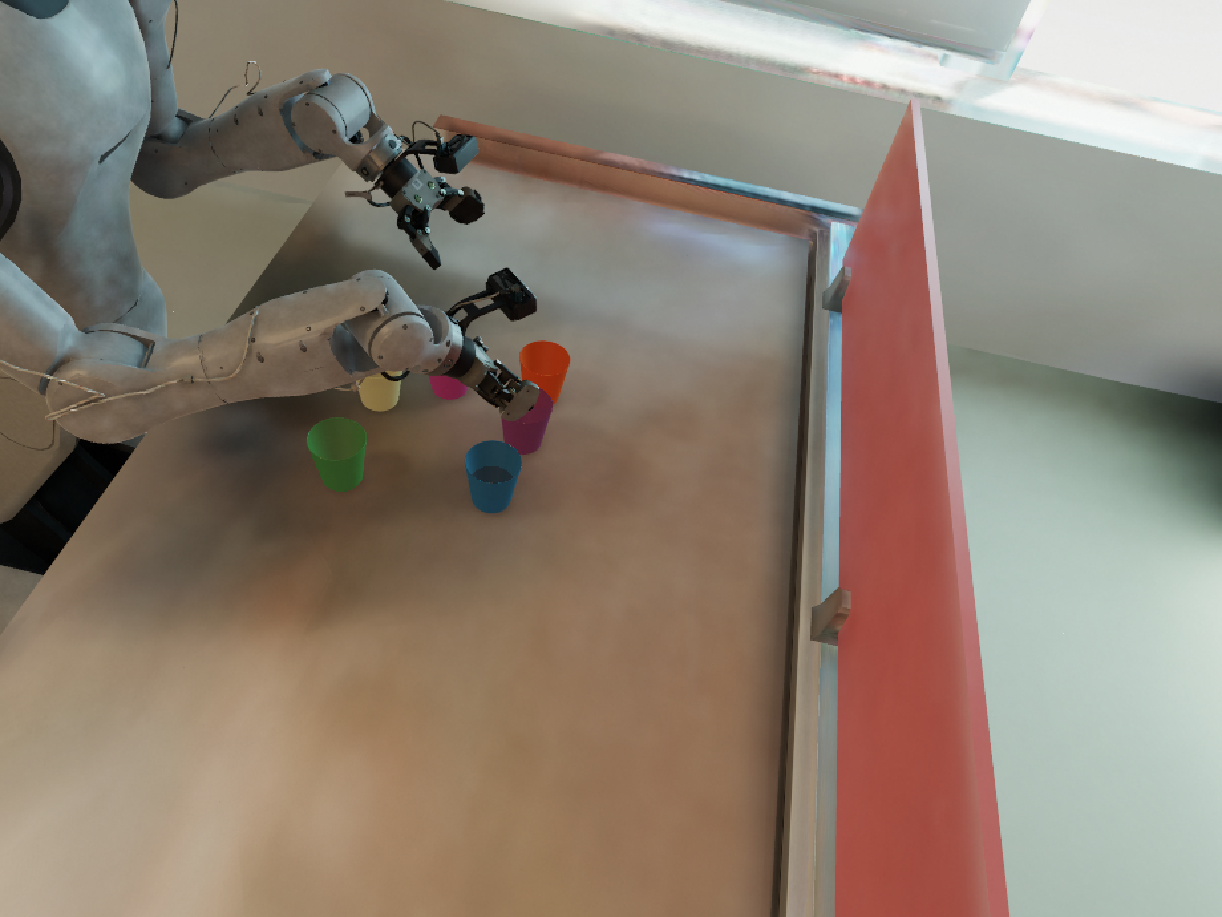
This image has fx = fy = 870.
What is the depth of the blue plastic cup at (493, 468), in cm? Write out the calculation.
Real size ~ 10.2 cm
Opposite edges: (493, 440), (493, 512)
Size in the image = 512 - 440 = 72 px
Distance from the camera = focal length * real size / size in the image = 870 * 10.2 / 72 = 123.2 cm
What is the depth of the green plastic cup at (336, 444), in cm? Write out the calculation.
Real size ~ 10.4 cm
Opposite edges: (336, 417), (336, 491)
Size in the image = 491 - 417 = 74 px
Distance from the camera = focal length * real size / size in the image = 870 * 10.4 / 74 = 122.3 cm
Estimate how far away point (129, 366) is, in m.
0.929
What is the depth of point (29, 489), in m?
1.413
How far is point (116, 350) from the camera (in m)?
0.944
